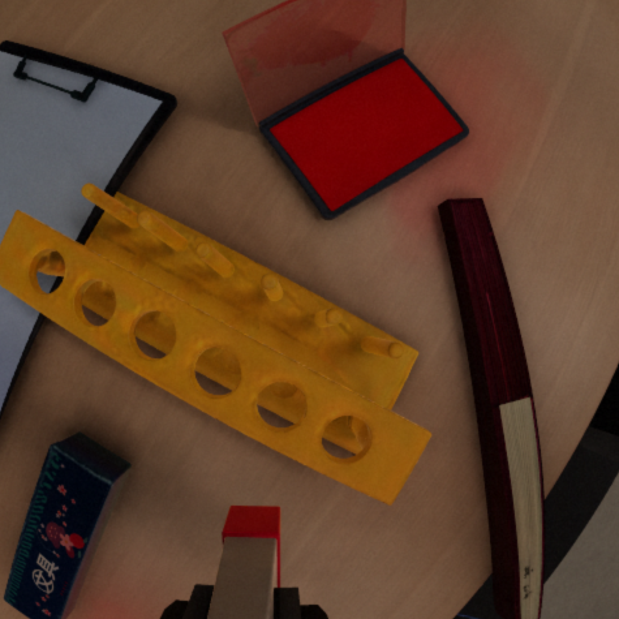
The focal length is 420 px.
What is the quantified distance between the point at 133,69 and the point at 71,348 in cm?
21.2

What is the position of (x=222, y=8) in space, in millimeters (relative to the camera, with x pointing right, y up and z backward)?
(-64, 239, -270)

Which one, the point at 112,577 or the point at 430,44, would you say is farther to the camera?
the point at 430,44

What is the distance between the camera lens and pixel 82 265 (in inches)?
6.69

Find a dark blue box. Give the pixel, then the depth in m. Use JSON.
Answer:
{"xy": [81, 486], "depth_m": 0.213}

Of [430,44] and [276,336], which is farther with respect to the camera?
[430,44]

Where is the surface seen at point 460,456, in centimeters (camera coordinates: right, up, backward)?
(10.5, -9.9, -26.4)

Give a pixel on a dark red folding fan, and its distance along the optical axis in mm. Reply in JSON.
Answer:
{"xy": [510, 442], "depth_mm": 244}

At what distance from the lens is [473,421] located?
0.872 feet

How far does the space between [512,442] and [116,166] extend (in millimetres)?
313

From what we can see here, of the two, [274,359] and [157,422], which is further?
[157,422]

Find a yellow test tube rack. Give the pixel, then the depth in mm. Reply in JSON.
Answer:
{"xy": [356, 382], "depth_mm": 246}

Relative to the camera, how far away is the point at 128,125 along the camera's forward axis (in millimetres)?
244

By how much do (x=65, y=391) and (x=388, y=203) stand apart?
0.834ft

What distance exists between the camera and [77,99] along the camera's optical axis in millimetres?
243

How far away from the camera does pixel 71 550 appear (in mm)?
211

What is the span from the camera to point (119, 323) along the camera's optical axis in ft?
0.557

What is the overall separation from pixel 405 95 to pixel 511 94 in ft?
0.312

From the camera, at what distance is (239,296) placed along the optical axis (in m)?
0.245

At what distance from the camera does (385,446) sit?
0.567ft
